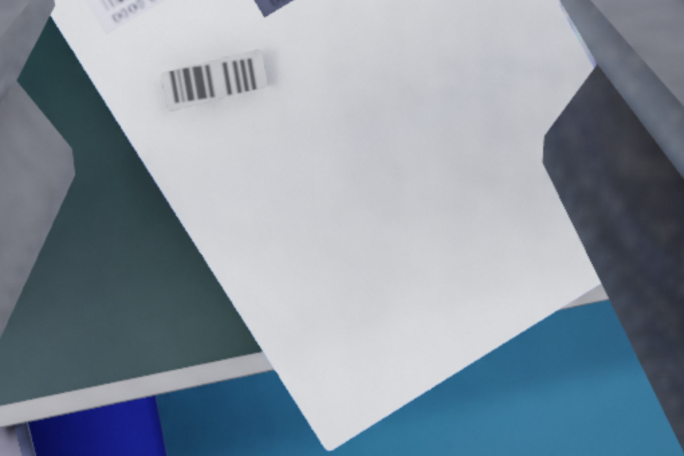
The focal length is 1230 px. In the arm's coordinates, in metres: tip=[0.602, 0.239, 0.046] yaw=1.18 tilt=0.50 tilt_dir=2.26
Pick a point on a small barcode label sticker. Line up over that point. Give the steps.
Small barcode label sticker: at (221, 83)
Spot straight below the gripper: (169, 154)
Error right in the picture ~ 0.008 m
Error up in the picture ~ 0.011 m
Picture right, in the arm's axes = (cos(yaw), sin(yaw)) = (cos(1.18), sin(1.18)) = (0.381, 0.925)
Picture up, in the arm's axes = (-sin(yaw), cos(yaw)) = (-0.925, 0.381)
Move = error right * picture right + error up * picture up = 0.008 * (0.381, 0.925) + 0.011 * (-0.925, 0.381) = (-0.007, 0.012) m
Goal = tip + move = (0.602, 0.239) + (-0.007, 0.012) = (0.595, 0.251) m
Length of the move = sqrt((-0.007)**2 + 0.012**2) = 0.014 m
Already lined up (within 0.02 m)? 0.014 < 0.02, so yes
